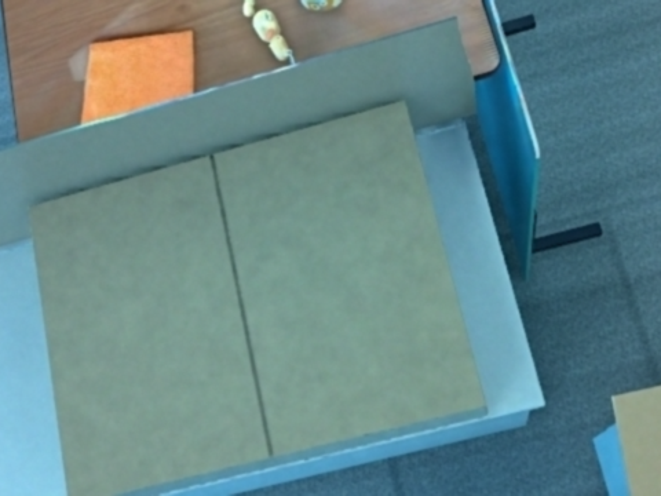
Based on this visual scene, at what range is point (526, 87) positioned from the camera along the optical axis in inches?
75.00

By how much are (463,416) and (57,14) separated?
77.0 cm

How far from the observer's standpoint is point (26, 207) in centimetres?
124.4

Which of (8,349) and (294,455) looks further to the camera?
(8,349)

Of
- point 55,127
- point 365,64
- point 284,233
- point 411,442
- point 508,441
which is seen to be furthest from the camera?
point 508,441

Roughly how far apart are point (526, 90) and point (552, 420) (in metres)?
0.649

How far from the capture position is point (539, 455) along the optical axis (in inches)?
68.07

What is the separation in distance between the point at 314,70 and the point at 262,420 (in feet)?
1.320

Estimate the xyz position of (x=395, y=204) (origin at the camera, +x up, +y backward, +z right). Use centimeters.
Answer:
(5.1, -113.4, 7.8)

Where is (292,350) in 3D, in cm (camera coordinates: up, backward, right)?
(-12.0, -111.2, -4.4)

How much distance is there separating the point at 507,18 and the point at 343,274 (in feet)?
3.358

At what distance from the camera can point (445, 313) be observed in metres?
1.091

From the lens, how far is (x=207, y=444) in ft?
3.619

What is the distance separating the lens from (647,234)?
1.791 meters

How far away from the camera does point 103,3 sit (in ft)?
4.282

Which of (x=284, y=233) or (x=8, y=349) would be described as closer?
(x=284, y=233)

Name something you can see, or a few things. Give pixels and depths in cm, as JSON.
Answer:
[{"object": "shipping box", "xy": [232, 361], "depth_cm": 112.2}, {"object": "small cream toy", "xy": [278, 47], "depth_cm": 121.5}]

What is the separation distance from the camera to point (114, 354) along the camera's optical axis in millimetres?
1150
